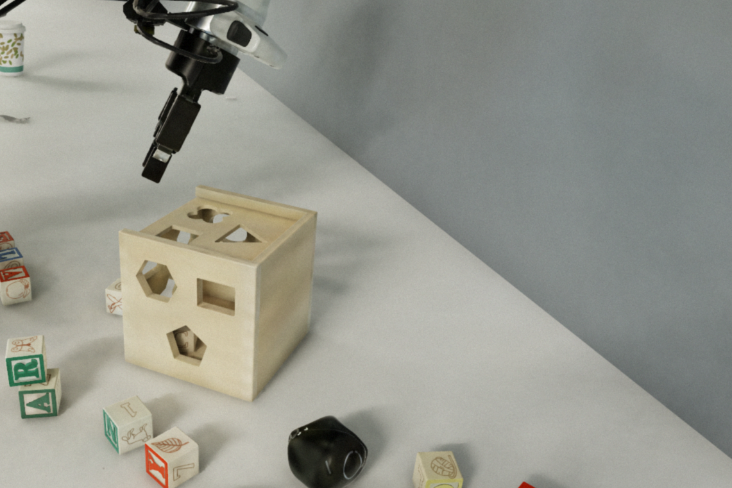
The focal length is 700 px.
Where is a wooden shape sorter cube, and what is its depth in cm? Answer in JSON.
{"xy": [240, 320], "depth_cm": 62.2}
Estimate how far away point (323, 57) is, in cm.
141.1
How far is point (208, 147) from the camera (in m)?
1.321
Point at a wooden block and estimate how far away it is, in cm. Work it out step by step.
Pixel: (175, 460)
Endpoints: (147, 473), (196, 443)
Size in the image = √((196 - 147)² + (473 - 443)²) = 57 px
True size ≈ 4.7 cm
Distance from the camera = focal length × true size / size in the image = 700 × 4.7 / 57 = 57.7 cm
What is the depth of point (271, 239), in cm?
67.3
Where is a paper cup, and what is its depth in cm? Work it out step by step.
Pixel: (9, 62)
Endpoints: (4, 75), (7, 20)
Size in the image = √((7 - 4)² + (75 - 20)²) = 55 px
True size ≈ 13.1 cm
Distance from the camera = focal length × true size / size in the image = 700 × 13.1 / 55 = 166.7 cm
